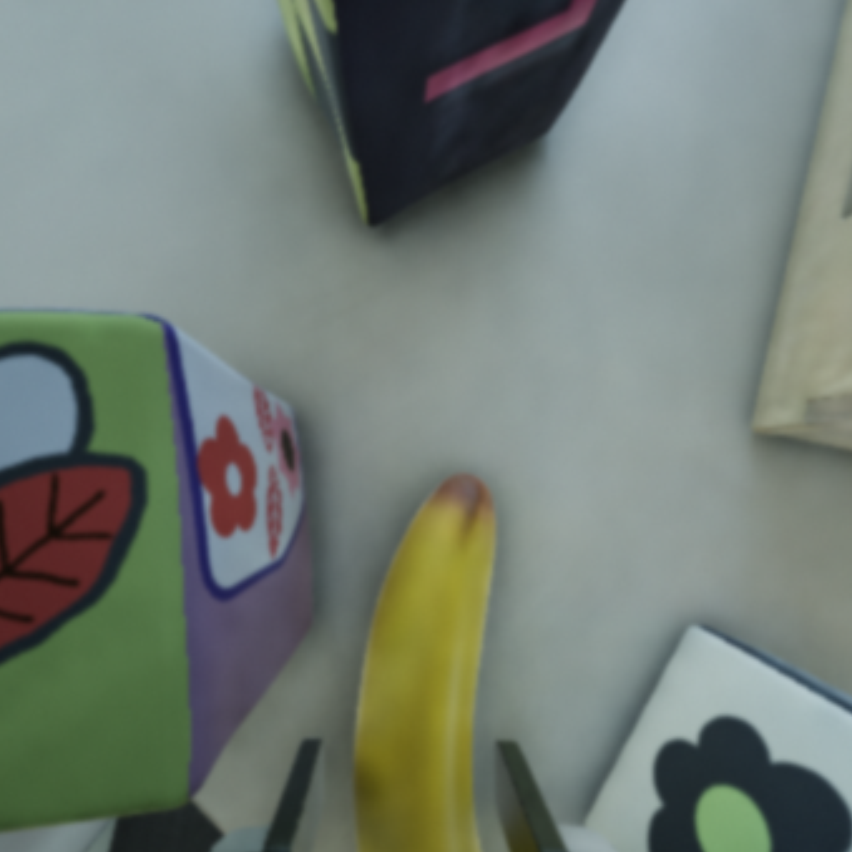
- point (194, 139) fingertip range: 0.222 meters
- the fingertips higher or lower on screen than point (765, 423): lower
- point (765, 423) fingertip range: 0.163 meters
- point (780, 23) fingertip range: 0.281 meters
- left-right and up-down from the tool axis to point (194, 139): left: 0.075 meters; up: 0.208 meters
